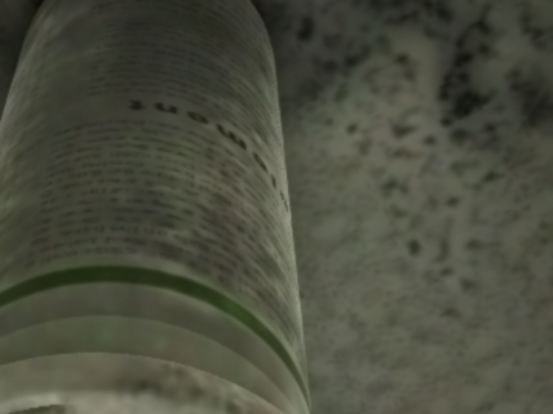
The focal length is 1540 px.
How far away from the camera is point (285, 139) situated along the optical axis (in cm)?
17.7

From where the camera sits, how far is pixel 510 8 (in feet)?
0.559

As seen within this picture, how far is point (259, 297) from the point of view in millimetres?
111

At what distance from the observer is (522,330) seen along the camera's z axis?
191 millimetres

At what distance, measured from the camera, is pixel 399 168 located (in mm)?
179

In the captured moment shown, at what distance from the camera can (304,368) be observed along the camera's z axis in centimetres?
11.3

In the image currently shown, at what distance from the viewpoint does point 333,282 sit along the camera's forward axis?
0.186 m

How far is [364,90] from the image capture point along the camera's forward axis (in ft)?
0.572

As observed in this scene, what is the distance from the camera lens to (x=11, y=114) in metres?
0.140
